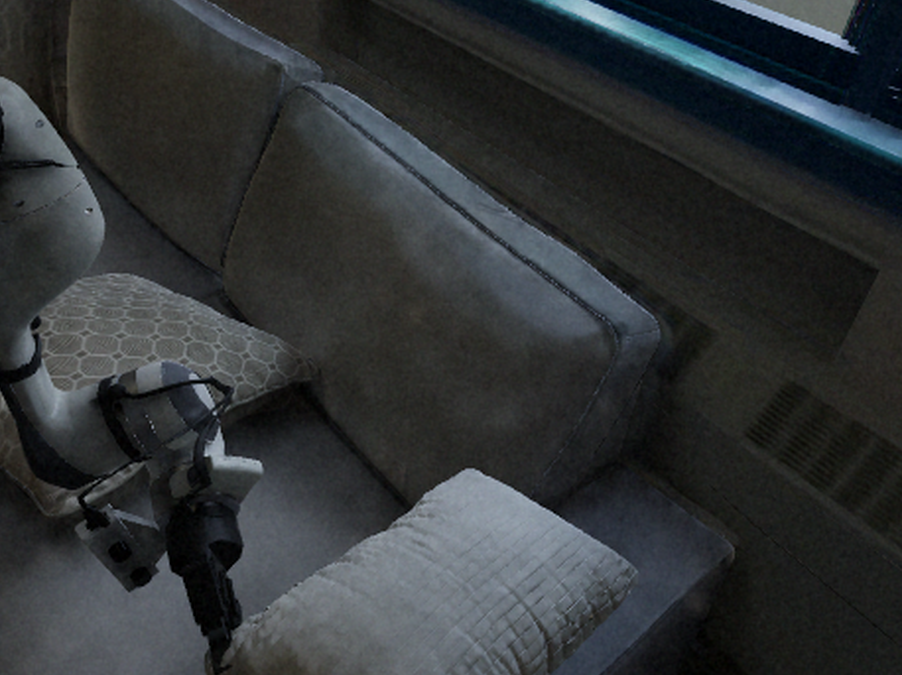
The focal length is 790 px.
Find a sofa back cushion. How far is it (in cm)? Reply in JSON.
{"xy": [209, 89], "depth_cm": 163.8}
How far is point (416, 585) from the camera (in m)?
0.80
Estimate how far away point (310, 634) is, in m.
0.76
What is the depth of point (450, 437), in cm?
119.6
